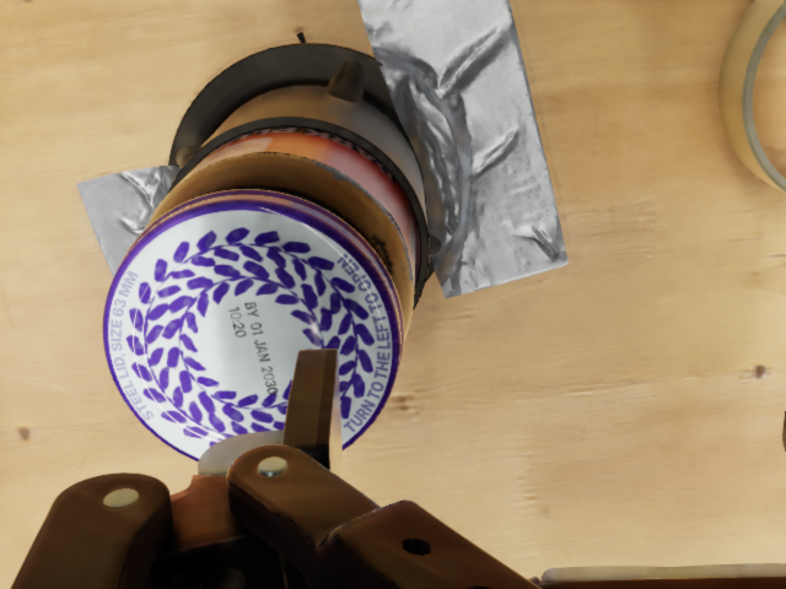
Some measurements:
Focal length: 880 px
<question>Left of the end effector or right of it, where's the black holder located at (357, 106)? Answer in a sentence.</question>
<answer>In the photo, the black holder located at (357, 106) is found to the left of the gripper.</answer>
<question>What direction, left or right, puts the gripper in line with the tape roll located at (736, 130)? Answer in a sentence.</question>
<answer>Compared with the jaws, the tape roll located at (736, 130) is off to the right.</answer>
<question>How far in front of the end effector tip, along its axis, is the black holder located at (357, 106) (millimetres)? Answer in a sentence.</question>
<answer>Along where the gripper points, the separation between its tips and the black holder located at (357, 106) is 130 mm.</answer>
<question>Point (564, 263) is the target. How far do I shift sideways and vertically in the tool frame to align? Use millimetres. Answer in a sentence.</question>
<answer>The in-plane displacement from the gripper axis to point (564, 263) amounts to 34 mm right and 32 mm down.</answer>
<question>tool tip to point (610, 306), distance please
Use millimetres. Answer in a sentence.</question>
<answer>The straight-line distance between the gripper tips and point (610, 306) is 168 mm.</answer>
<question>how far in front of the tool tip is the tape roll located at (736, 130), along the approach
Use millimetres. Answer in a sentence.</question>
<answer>Moving straight along its axis, the tool tip reaches the level of the tape roll located at (736, 130) after 138 mm.</answer>
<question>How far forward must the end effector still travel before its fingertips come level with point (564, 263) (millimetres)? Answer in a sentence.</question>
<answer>To be level with point (564, 263), the gripper must still advance 153 mm.</answer>
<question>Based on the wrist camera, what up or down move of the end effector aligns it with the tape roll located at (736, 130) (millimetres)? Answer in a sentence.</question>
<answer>In the gripper's frame, the tape roll located at (736, 130)'s up/down displacement from the approach line is 20 mm up.</answer>
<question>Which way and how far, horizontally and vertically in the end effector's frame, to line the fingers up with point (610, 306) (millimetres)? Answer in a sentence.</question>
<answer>The sideways and vertical offset from the gripper's axis to point (610, 306) is 53 mm right and 49 mm down.</answer>
